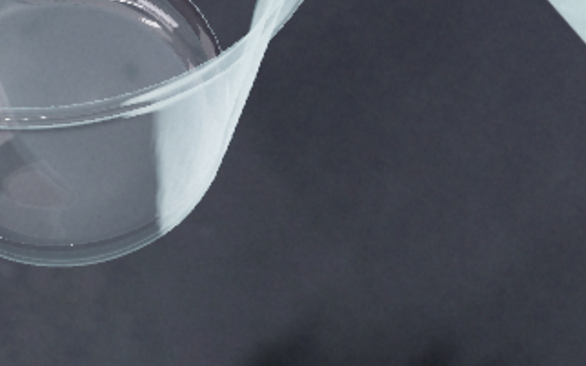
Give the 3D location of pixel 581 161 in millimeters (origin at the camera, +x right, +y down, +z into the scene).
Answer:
(97, -7, 250)

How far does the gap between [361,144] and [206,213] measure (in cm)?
5.3

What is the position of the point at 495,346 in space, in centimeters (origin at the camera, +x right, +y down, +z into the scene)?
(6.1, 4.9, 22.5)

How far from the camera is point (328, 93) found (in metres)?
0.237

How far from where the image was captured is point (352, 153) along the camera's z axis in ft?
0.765

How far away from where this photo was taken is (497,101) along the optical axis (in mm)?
250

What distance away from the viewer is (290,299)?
0.709 ft

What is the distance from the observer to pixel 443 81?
0.812 feet

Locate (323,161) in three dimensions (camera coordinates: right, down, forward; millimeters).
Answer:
(9, -7, 230)

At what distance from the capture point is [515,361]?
0.225m

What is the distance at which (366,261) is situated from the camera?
0.735 ft

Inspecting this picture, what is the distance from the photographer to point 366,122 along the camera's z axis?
9.34 inches

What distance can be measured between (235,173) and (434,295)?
0.228 ft

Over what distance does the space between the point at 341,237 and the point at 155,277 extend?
0.055 meters

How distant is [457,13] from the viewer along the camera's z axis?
10.10 inches
